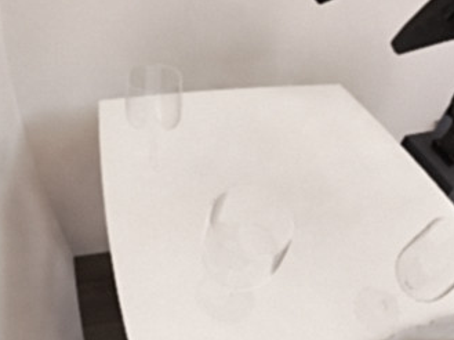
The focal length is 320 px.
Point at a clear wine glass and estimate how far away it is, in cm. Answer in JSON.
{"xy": [251, 223], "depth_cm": 23.8}
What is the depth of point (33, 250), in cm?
53.0
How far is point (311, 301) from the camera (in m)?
0.282
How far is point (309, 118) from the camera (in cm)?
52.6
